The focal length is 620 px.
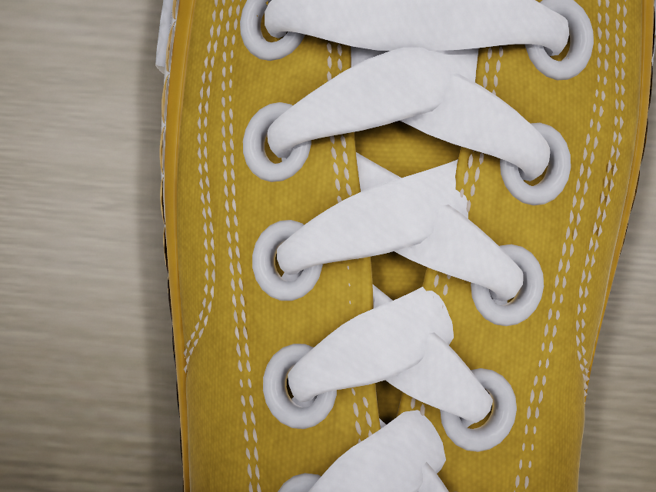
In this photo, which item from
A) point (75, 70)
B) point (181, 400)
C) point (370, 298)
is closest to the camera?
point (370, 298)

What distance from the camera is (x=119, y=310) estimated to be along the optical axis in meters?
0.14

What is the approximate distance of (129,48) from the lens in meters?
0.14

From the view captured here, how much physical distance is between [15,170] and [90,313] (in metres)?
0.04

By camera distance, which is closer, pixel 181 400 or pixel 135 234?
pixel 181 400

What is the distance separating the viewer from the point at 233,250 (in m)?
0.10

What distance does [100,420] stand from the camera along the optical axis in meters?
0.14

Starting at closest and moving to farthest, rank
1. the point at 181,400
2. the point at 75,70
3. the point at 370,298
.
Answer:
the point at 370,298 → the point at 181,400 → the point at 75,70

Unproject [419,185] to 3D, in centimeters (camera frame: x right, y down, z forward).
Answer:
(1.2, -0.8, 8.4)

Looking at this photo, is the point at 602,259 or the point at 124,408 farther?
the point at 124,408

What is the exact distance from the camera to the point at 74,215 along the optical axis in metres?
0.14

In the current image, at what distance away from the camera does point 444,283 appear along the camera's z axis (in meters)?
0.09

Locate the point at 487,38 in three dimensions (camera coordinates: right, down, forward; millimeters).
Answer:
(21, -28, 83)

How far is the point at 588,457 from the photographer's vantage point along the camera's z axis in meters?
0.14

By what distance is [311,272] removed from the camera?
8.8 cm

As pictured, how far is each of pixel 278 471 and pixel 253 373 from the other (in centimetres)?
1.4

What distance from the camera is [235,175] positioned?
96mm

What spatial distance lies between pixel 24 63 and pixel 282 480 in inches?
4.29

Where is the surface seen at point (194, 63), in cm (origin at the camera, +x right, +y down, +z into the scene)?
(-2.1, -3.0, 10.1)

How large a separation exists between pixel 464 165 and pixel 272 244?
3.0 cm

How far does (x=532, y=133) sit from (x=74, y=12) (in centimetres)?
10.6

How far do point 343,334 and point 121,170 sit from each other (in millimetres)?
79
